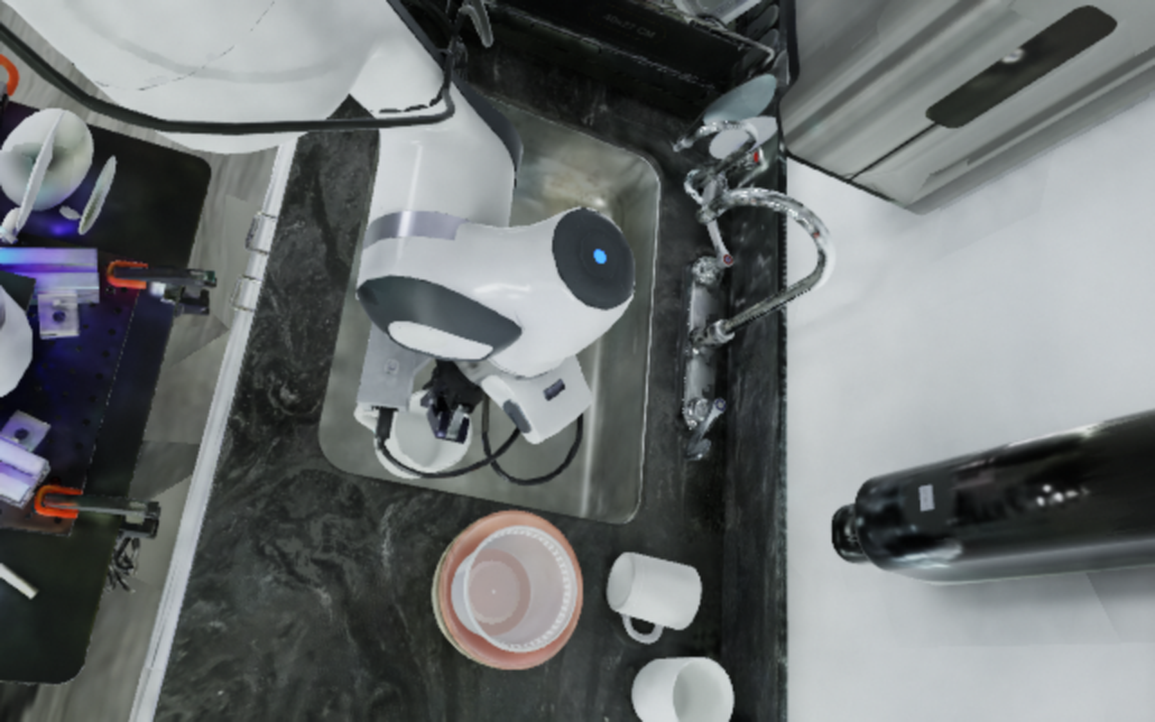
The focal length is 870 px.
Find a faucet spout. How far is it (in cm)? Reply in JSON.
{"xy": [803, 287], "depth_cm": 96.6}
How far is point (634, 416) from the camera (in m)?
1.124
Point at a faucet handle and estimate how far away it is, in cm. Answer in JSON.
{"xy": [692, 453], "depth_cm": 99.0}
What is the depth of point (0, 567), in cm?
83.7
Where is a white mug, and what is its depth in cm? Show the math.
Location: (656, 583)
Edge pixels: (606, 590), (696, 611)
Span in pixels = sqrt((696 - 606)^2 + (611 - 590)^2) = 92 px
Real span: about 10.2 cm
Depth = focal length * real span / span in pixels = 870 * 10.2 / 92 = 96.5 cm
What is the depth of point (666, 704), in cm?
89.8
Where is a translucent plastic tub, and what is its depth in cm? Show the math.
Location: (506, 569)
Edge pixels: (475, 633), (561, 547)
Span in pixels = sqrt((561 - 475)^2 + (633 - 547)^2) = 122 px
Real span: about 12.1 cm
Depth = focal length * real span / span in pixels = 870 * 12.1 / 122 = 86.3 cm
